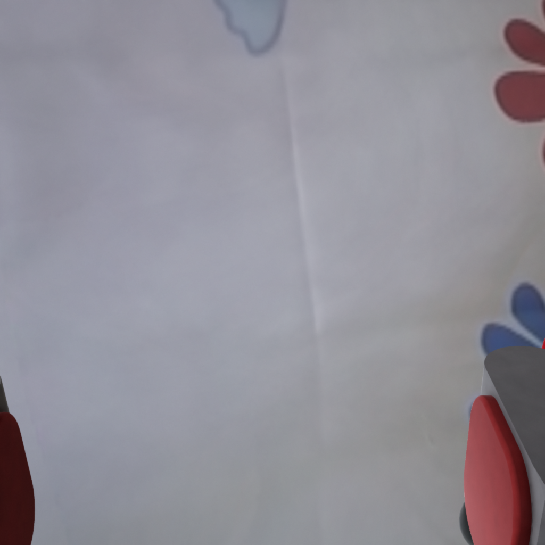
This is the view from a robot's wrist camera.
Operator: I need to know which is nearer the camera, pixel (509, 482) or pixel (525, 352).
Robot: Pixel (509, 482)
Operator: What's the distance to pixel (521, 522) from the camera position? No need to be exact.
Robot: 9 cm
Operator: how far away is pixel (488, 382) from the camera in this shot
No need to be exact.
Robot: 11 cm
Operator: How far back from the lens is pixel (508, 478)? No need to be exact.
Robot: 9 cm
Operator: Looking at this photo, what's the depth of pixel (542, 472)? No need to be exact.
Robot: 8 cm
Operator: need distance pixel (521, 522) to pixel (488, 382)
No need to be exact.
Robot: 3 cm
